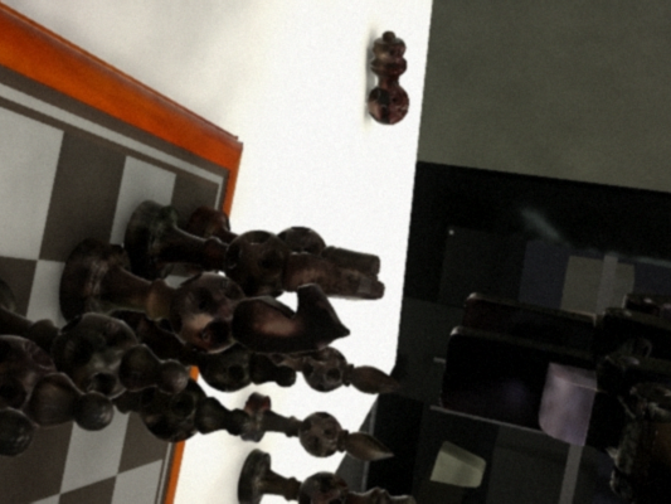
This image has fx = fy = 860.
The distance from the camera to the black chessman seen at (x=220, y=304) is 25.9 cm.
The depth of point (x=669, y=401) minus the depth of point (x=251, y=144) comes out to -25.1 cm.
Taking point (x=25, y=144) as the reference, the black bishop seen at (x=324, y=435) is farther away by 25.2 cm.
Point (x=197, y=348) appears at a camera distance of 26.9 cm.
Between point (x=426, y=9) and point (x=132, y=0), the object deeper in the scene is point (x=426, y=9).
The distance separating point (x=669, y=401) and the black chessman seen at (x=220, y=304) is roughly 12.7 cm.
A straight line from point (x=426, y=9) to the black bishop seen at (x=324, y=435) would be 45.0 cm long.
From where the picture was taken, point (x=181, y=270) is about 35.1 cm away.
